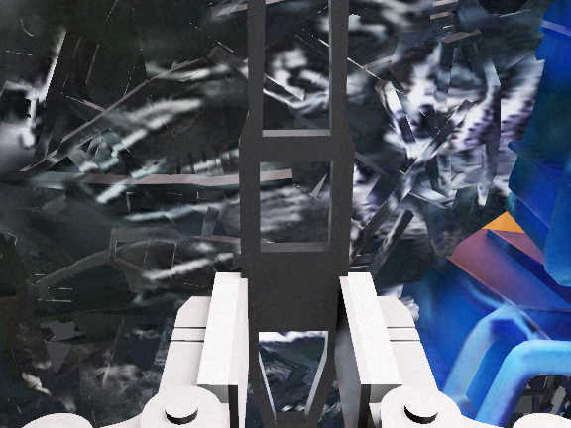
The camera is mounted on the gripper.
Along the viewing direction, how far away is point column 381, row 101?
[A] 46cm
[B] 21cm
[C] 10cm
B
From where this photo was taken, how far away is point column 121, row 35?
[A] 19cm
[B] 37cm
A
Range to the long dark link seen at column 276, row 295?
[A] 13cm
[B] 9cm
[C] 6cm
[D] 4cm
A
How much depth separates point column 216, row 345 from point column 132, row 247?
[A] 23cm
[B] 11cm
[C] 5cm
B
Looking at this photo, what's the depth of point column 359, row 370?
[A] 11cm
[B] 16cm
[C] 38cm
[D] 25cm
A
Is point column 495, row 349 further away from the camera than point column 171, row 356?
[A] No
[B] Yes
B
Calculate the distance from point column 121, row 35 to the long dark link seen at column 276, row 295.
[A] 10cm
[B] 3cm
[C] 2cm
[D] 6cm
A
